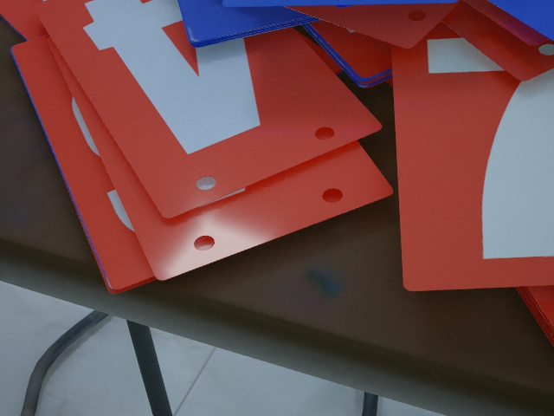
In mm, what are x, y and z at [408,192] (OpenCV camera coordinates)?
(39, -5, 336)

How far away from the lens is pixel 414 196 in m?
0.335

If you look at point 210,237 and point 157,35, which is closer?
point 210,237

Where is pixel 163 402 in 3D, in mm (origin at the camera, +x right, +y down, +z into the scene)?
(-111, 189, 1101)

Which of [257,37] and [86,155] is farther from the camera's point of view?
[257,37]

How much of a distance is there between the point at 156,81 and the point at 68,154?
0.139 feet

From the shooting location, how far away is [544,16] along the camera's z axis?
36.6 cm

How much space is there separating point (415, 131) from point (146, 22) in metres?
0.126

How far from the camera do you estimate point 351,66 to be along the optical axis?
392 mm

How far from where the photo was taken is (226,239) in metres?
0.345

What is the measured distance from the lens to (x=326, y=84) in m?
0.389

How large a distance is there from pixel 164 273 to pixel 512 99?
12.4 cm

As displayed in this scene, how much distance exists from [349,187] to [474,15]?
83 mm

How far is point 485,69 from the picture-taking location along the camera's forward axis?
37.4cm

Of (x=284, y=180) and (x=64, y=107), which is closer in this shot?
(x=284, y=180)

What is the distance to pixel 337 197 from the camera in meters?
0.356

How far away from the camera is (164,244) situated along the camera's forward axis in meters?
0.346

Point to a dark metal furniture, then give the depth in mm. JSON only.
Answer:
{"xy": [147, 348], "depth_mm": 1060}
